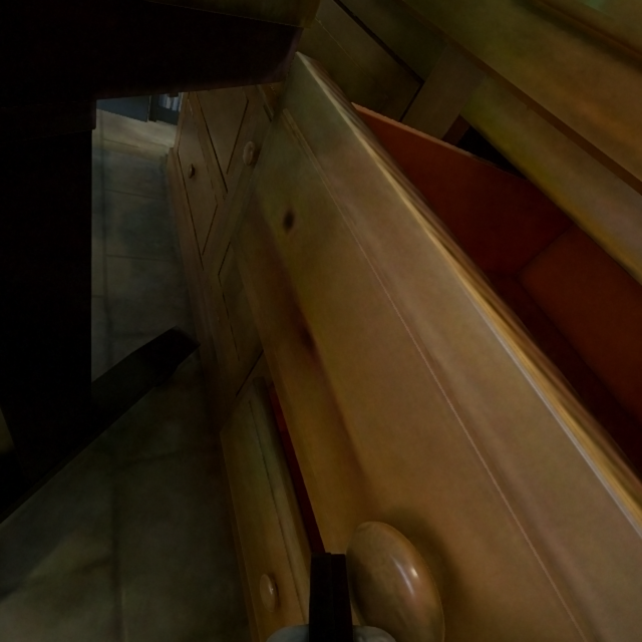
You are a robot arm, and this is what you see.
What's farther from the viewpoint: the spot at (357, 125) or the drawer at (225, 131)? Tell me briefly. the drawer at (225, 131)
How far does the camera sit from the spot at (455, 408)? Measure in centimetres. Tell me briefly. That's 12.0 cm.
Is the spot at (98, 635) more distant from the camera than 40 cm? yes
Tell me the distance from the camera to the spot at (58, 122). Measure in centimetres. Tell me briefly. Roughly 22.1 cm.
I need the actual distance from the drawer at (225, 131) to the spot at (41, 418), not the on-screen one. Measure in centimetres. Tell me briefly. Close to 66.0 cm.
